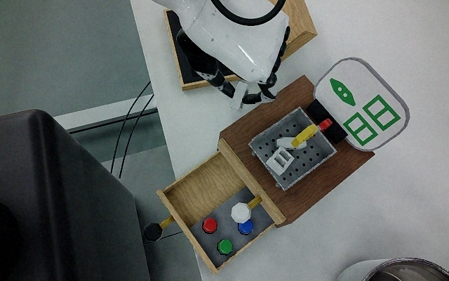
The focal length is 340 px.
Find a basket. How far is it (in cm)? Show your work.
Position in the image: (302, 157)
Edge pixels: (265, 167), (329, 119)
Apparent size = sqrt((329 - 265)^2 + (167 - 119)^2) = 80 px
True size: about 10.1 cm
Depth = focal length * true size / apparent size = 340 * 10.1 / 80 = 42.9 cm
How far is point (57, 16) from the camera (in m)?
1.57
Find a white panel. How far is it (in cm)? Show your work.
Position in the image: (351, 79)
Edge pixels: (327, 70), (392, 139)
Apparent size = sqrt((392 - 327)^2 + (139 - 70)^2) = 95 px
True size: about 11.6 cm
Depth = focal length * true size / apparent size = 340 * 11.6 / 95 = 41.5 cm
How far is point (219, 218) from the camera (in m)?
0.48
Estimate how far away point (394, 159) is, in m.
0.55
